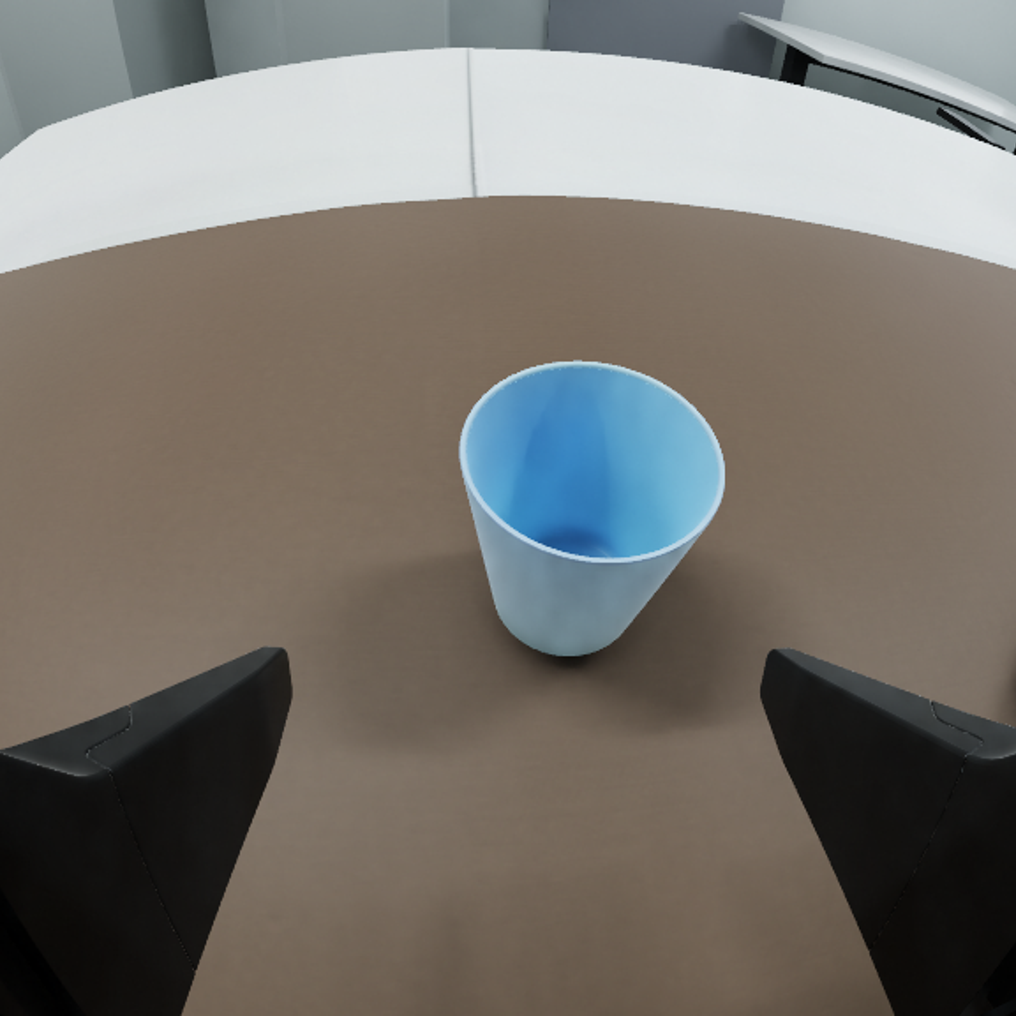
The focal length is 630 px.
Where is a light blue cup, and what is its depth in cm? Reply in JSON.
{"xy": [554, 535], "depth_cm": 25.2}
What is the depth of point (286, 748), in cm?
20.1
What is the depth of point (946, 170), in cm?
67.3
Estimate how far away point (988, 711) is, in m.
0.210
